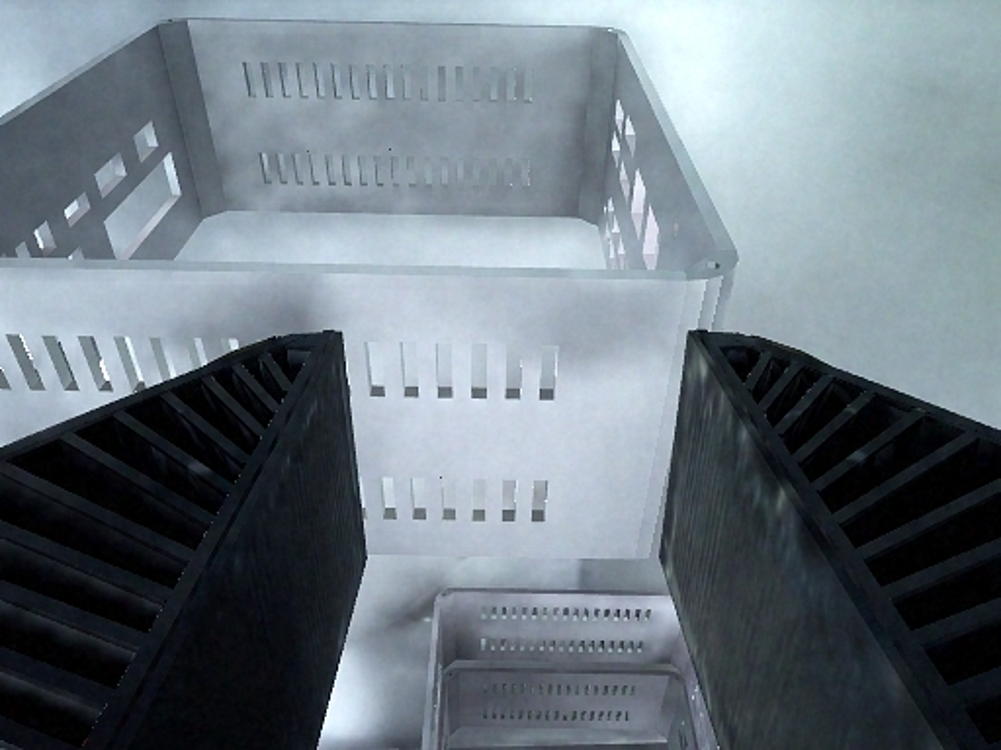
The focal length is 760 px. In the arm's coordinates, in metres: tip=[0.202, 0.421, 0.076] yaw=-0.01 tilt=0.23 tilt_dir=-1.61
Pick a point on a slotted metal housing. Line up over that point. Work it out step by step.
Slotted metal housing: at (583, 108)
Going straight down, the gripper lands at: (469, 293)
Gap right in the image: about 0.027 m
Gap up in the image: about -0.020 m, after correcting for the viewing angle (in raw pixels, the point is above the landing spot)
Image right, in the arm's axes = (cos(yaw), sin(yaw)) = (cos(-0.01), sin(-0.01)) = (1.000, -0.010)
Image up, in the arm's axes = (-sin(yaw), cos(yaw)) = (0.010, 1.000)
Move = gap right * image right + gap up * image up = 0.027 * (1.000, -0.010) + (-0.020) * (0.010, 1.000) = (0.027, -0.020) m
New position = tip + move = (0.202, 0.421) + (0.027, -0.020) = (0.229, 0.401) m
Distance to move = sqrt(0.027^2 + (-0.020)^2) = 0.034 m
Lined up before moving (within 0.02 m)? 0.034 >= 0.02, so no
